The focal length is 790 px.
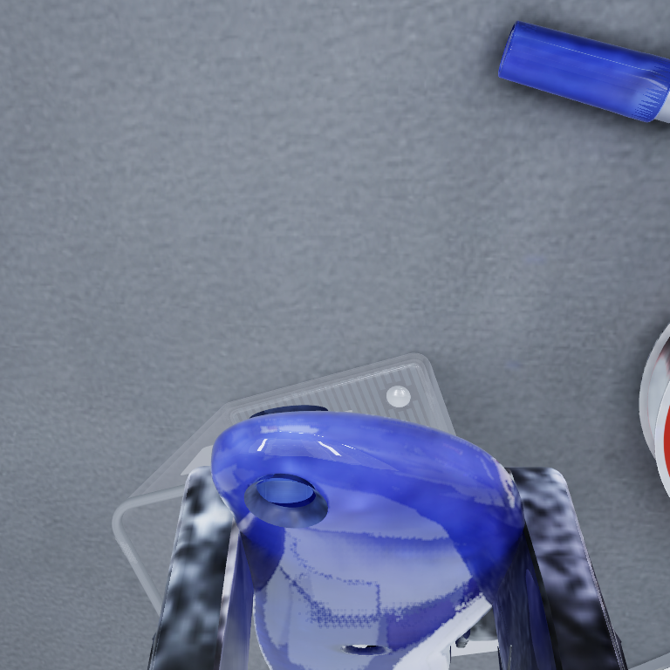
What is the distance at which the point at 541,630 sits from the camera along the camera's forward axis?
77 millimetres

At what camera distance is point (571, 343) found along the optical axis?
26.6 centimetres

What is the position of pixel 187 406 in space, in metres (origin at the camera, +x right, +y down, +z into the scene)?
(-0.056, 0.027, 0.301)

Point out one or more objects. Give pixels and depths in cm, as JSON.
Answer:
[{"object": "blue box cutter", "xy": [364, 504], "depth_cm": 7.1}]

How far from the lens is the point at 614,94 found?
21.8 centimetres

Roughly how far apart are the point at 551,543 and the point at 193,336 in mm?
218

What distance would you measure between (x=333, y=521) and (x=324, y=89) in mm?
197

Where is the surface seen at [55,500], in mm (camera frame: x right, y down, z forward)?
(-117, 69, 330)

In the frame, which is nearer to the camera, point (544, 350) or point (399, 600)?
point (399, 600)

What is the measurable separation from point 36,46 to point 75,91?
0.02 metres

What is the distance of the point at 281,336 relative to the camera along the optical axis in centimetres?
27.9

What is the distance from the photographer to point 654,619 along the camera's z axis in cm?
30.6

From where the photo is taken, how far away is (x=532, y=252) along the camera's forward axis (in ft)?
0.84

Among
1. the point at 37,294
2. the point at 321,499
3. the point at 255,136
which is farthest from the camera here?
the point at 37,294

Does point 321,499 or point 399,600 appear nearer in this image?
point 321,499

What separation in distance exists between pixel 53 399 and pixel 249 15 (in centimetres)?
16.4

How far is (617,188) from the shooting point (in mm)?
244

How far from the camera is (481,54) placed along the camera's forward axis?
0.23 meters
